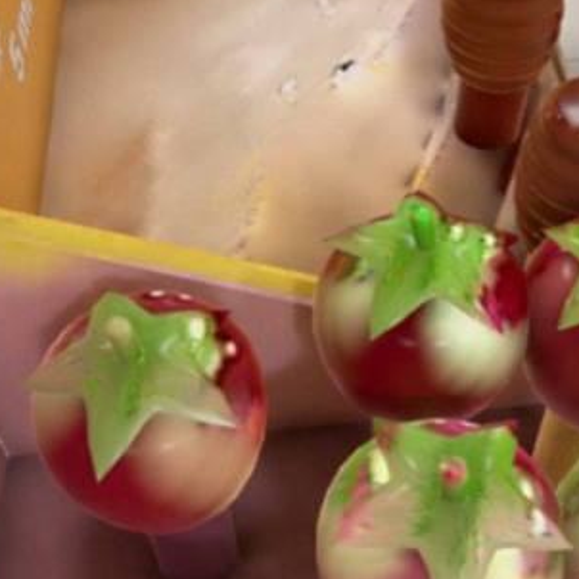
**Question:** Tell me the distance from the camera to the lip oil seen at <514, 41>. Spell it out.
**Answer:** two hundred twenty-six millimetres

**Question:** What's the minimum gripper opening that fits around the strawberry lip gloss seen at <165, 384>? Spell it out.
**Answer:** thirty-five millimetres

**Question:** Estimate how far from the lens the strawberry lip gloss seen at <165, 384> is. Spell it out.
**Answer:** one hundred thirty-eight millimetres

